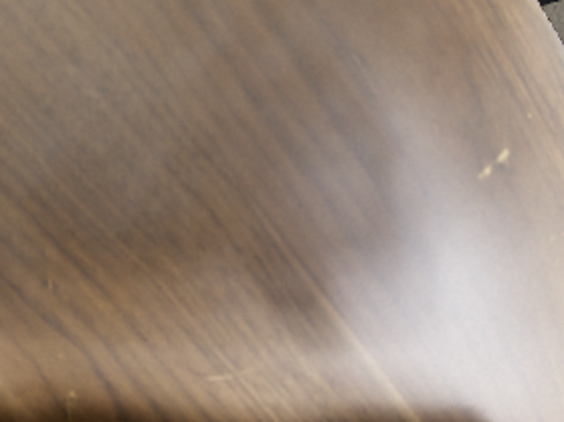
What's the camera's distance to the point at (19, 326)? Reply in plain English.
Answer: The point at (19, 326) sits about 15.2 cm away.
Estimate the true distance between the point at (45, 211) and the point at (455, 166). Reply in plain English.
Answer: Looks like 12.2 cm.
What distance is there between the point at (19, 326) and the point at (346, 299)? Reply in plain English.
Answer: 10.5 cm or so.
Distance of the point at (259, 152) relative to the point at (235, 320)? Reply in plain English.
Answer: Approximately 5.1 cm.
